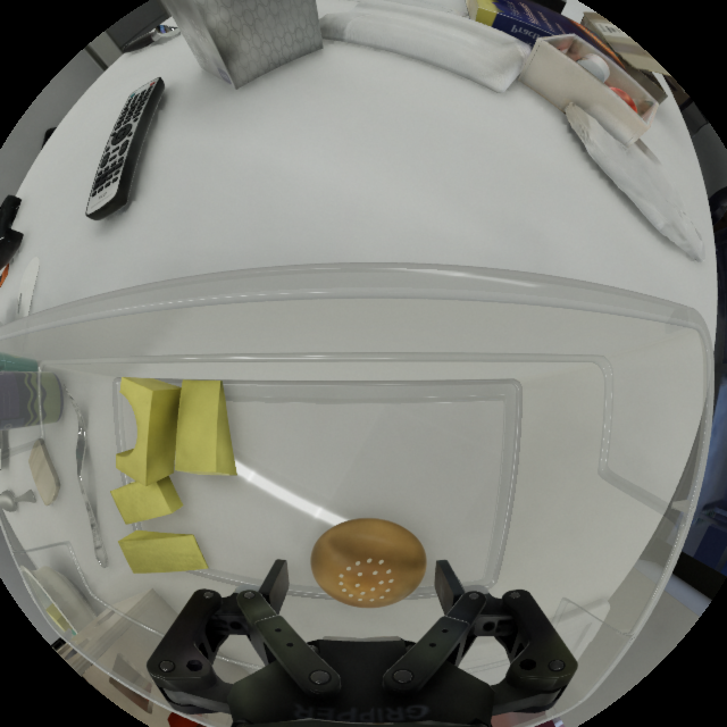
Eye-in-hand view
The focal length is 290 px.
distance from camera to the white crumpled plastic bag at pixel <587, 128>: 0.140 m
the remote control at pixel <122, 149> depth from viewpoint: 0.150 m
deeper of the toy bun at pixel <348, 568> and the small open box at pixel <559, 102>: the small open box
